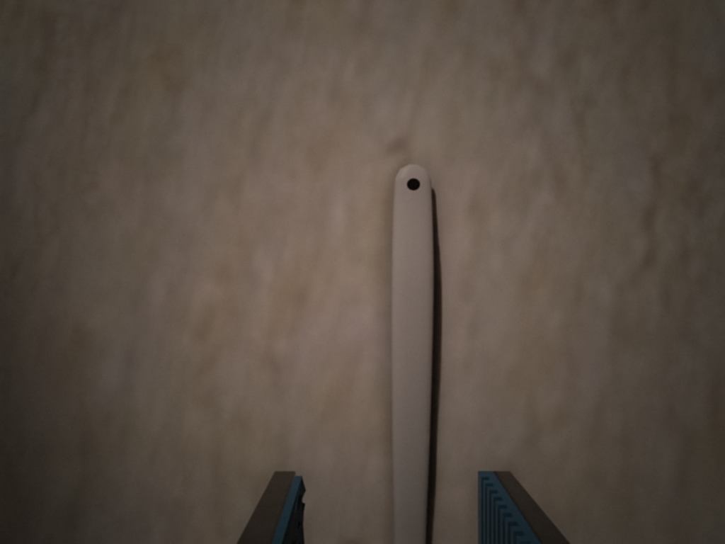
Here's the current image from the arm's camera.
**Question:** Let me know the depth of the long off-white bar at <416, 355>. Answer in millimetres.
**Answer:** The camera is 160 millimetres from the long off-white bar at <416, 355>.

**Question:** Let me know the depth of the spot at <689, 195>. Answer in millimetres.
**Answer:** Maybe 169 millimetres.

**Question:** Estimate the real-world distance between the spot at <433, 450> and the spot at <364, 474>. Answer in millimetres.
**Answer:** Straight line: 24 millimetres.

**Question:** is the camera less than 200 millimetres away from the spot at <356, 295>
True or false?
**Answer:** True.

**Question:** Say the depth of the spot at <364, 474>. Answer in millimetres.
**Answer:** The camera is 169 millimetres from the spot at <364, 474>.

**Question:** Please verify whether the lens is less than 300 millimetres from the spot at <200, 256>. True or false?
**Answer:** True.

